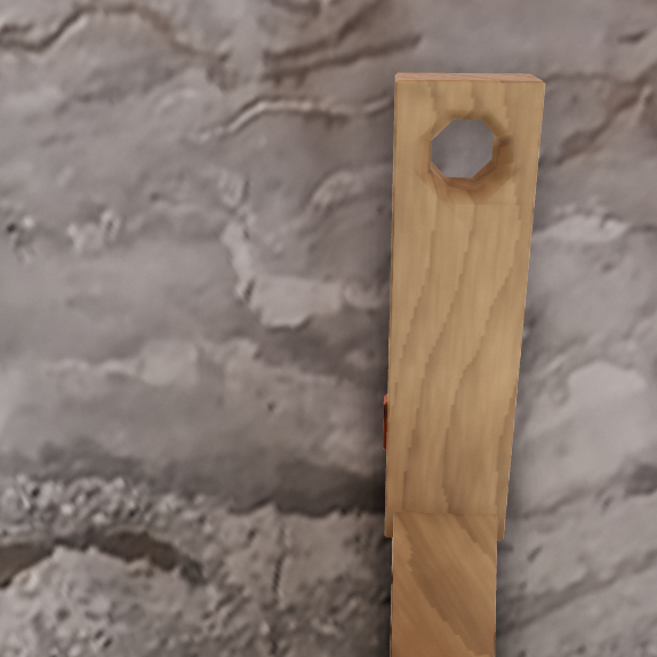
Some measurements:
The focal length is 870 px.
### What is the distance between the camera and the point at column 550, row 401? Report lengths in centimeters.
~11.6 centimeters

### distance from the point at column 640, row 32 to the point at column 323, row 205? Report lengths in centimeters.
~5.0 centimeters

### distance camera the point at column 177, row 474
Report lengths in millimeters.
~118 millimeters

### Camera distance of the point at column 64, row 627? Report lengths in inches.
~4.6 inches

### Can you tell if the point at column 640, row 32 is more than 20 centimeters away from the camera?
no

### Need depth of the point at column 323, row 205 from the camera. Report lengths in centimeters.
~12.2 centimeters

